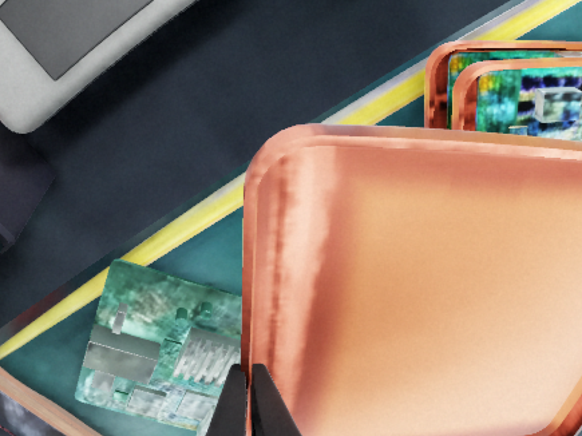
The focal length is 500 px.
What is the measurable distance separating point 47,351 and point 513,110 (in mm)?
257

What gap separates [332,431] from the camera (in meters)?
0.152

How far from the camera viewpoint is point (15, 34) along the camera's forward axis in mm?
634

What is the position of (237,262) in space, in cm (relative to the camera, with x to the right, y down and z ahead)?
(-2.5, 2.1, 23.1)

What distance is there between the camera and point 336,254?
11.4 cm

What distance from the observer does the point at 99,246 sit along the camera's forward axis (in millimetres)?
1081

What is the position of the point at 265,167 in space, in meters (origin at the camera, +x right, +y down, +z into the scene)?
(-0.004, -0.009, 0.089)

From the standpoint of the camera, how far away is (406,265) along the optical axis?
118mm

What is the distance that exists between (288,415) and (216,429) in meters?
0.016

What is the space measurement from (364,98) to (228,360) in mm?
145

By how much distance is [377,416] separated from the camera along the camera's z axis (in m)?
0.150

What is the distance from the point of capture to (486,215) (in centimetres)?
11.2

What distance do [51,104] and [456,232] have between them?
75.3 cm

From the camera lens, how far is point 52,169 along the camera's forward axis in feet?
3.169

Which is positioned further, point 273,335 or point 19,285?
point 19,285

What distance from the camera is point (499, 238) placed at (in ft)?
0.382

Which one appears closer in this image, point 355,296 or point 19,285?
point 355,296

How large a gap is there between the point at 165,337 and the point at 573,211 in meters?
0.200

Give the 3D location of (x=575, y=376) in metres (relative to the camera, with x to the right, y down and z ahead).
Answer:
(0.103, 0.054, 0.154)

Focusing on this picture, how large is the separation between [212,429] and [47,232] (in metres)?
1.092
